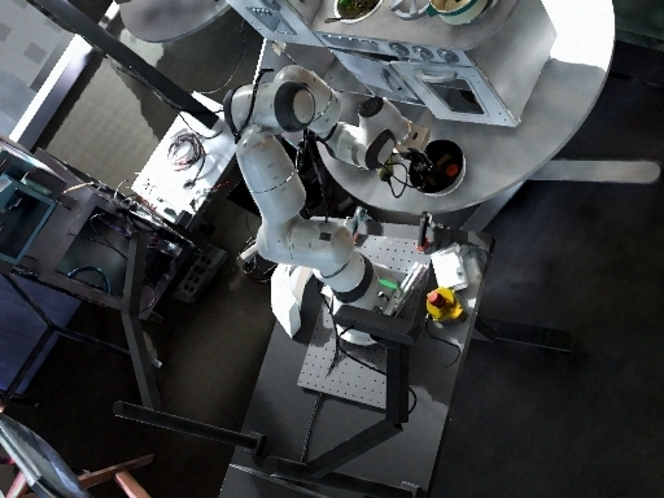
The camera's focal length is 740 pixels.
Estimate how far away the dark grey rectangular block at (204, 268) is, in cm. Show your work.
True size ≈ 31.1 cm
Opposite edges: (182, 300), (219, 248)
Size in the image = √((219 - 182)² + (300 - 248)²) = 64 px
Depth = focal length · true size / size in the image = 740 · 31.1 / 64 = 359.6 cm
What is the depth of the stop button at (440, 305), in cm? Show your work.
True size ≈ 9.9 cm
Opposite edges: (426, 304), (466, 309)
Size in the image = √((466 - 426)² + (309 - 304)²) = 40 px
Depth = focal length · true size / size in the image = 740 · 9.9 / 40 = 183.2 cm
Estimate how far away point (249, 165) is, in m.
1.550
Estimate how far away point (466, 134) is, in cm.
217.9
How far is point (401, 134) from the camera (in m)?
1.921
